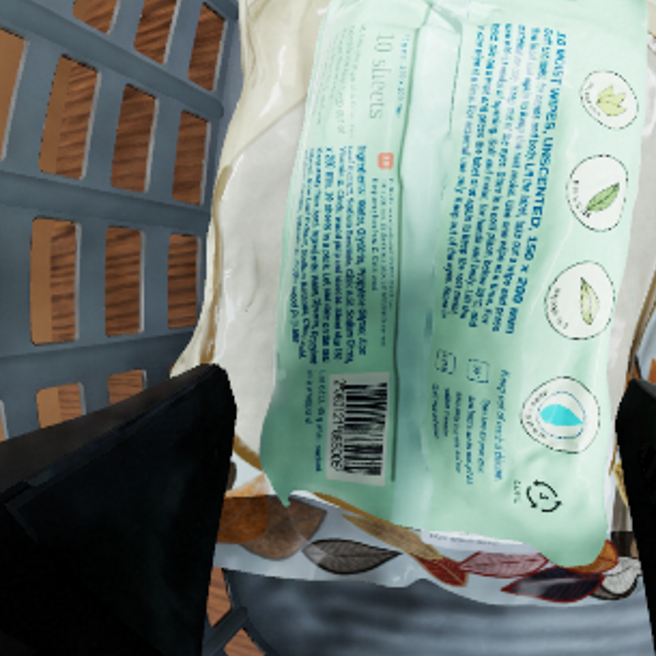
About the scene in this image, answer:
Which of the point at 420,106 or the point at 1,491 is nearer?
the point at 1,491

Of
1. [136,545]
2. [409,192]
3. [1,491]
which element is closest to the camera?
[1,491]

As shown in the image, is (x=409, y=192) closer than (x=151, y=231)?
Yes

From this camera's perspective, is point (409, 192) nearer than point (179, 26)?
Yes

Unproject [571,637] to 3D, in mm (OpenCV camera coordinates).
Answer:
(79, 119, 135)

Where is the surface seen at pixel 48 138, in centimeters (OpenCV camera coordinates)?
(-15.9, -9.2, 21.8)

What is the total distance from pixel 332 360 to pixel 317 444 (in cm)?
2.0

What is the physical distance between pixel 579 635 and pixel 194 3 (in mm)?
247

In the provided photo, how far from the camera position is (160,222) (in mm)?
123

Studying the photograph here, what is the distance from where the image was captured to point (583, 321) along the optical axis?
7.3cm

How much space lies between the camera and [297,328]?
0.332 feet

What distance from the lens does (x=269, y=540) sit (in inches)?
4.96

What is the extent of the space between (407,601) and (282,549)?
2.36 inches

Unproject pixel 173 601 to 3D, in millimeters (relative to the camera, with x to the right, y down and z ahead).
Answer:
(-30, 48, 74)

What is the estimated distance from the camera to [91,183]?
0.10 m

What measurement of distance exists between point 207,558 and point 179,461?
23mm

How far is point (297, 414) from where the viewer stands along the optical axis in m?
0.10

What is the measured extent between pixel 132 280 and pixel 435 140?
171 millimetres

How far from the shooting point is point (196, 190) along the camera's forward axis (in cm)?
19.5

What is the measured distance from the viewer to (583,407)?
0.241 feet

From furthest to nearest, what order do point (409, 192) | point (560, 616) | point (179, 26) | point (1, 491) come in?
point (560, 616), point (179, 26), point (409, 192), point (1, 491)

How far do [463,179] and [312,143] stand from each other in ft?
0.10

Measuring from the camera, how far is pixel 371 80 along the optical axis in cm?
7.9
